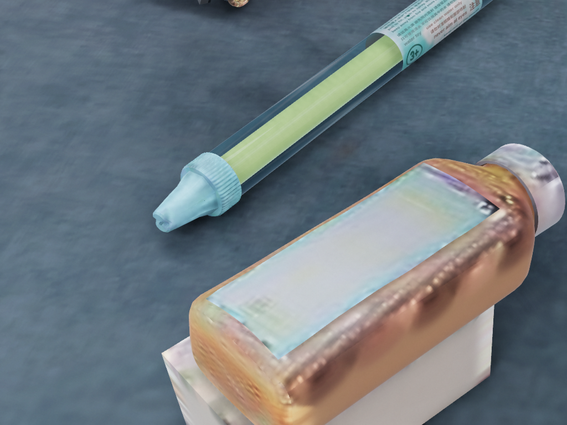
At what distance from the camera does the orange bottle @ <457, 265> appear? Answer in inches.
16.3 inches
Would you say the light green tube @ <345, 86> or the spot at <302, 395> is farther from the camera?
the light green tube @ <345, 86>
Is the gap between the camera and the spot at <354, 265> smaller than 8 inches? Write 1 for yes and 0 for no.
0
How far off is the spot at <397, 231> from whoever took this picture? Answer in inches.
16.7 inches
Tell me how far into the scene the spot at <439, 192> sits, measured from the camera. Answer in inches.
17.3 inches
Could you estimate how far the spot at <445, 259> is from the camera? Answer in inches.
16.3 inches
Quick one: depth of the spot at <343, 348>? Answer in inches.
15.3 inches
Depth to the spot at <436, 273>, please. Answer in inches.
16.2 inches
